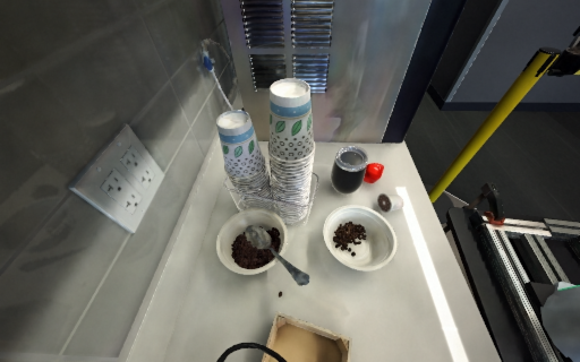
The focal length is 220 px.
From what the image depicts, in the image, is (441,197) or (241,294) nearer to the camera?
(241,294)

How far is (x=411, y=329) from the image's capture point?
406mm

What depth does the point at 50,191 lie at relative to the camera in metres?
0.218

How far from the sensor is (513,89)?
92.3cm

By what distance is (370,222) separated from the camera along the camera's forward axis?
1.700 feet

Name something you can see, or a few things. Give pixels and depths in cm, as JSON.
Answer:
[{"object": "clear cup holder tray", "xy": [257, 201], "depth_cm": 51.1}, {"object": "bowl", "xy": [375, 252], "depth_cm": 49.6}, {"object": "black tumbler", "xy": [340, 173], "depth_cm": 54.1}, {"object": "silver spoon", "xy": [263, 242], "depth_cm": 50.3}]

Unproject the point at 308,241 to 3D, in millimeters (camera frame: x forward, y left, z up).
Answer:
(523, -45, -146)

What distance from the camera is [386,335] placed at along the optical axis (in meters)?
0.401

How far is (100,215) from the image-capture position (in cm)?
27.2

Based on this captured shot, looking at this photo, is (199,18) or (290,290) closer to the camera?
(290,290)

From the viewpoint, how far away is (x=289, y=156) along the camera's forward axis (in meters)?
0.374

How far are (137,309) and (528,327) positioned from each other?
70.6 centimetres

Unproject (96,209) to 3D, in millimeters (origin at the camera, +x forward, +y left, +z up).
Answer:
(268, 239, -36)

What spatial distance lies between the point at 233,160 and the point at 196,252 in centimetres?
24.8

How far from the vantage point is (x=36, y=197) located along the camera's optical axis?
0.207 meters

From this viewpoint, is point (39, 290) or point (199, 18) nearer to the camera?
point (39, 290)

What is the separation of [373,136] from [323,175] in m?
0.231

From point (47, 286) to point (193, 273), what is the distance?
0.934 ft
